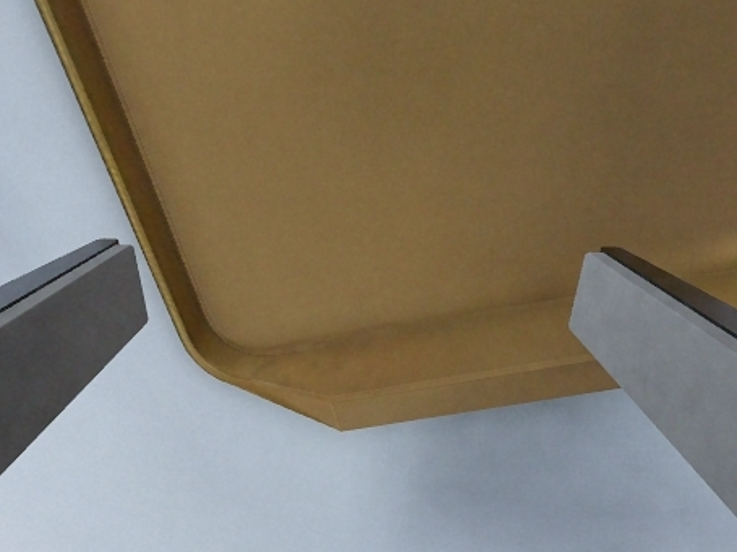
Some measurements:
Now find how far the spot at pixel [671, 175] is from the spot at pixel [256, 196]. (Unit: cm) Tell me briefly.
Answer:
18.3cm or so.
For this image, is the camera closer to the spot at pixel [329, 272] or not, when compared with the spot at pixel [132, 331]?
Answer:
no
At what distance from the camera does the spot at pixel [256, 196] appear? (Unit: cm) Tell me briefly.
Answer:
Around 19.3cm.
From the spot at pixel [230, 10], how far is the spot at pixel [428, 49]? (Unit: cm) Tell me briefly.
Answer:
It's about 7.8cm.
